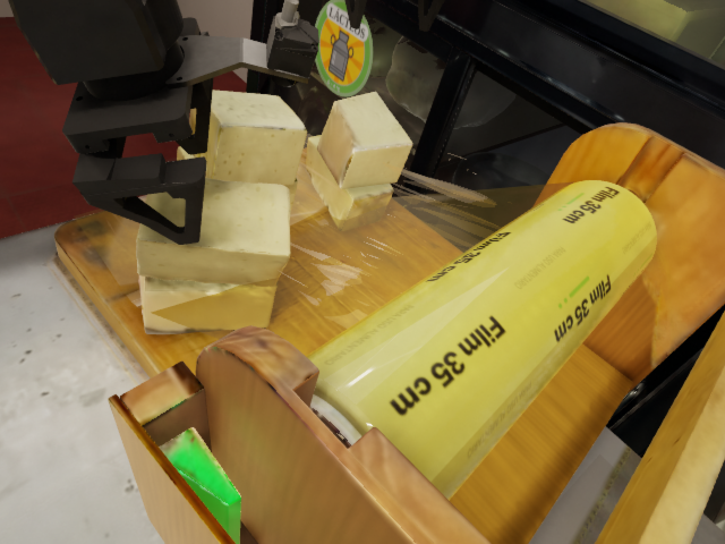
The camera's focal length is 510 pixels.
Of the pale yellow cheese block at 177,290 and pixel 289,77, the one sitting further away is the pale yellow cheese block at 177,290.
The distance separating pixel 236,236 and the pale yellow cheese block at 177,290 is roughly 7.3cm.
Looking through the camera, pixel 52,413 is about 39.0cm away.
When pixel 44,394 and pixel 566,298 are compared by camera distance, the farther is pixel 44,394.
From the lens, pixel 448,438 is about 23.5cm away.
From where the picture was taken, pixel 236,236 is about 37.0cm away.
Relative to the camera, pixel 309,526 sits at a depth of 21.6cm.
The vector from pixel 566,298 to pixel 309,526 has a length of 20.7cm.
